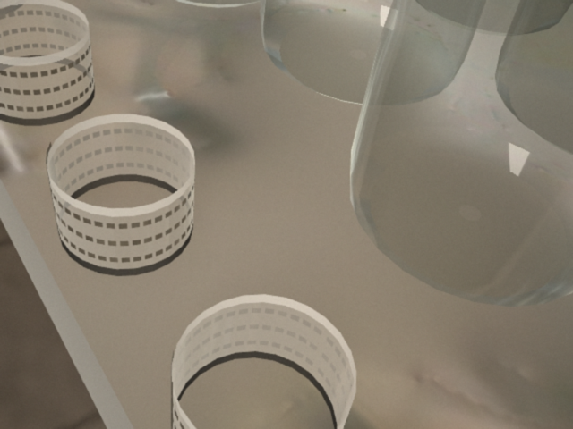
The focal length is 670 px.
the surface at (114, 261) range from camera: 14.9 centimetres
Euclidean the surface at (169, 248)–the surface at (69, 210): 2.4 centimetres
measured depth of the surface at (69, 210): 14.1 centimetres
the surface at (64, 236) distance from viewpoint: 15.1 centimetres
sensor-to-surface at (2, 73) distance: 17.3 centimetres
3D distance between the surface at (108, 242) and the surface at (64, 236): 1.4 centimetres
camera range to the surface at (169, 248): 15.3 centimetres
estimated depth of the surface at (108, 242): 14.4 centimetres
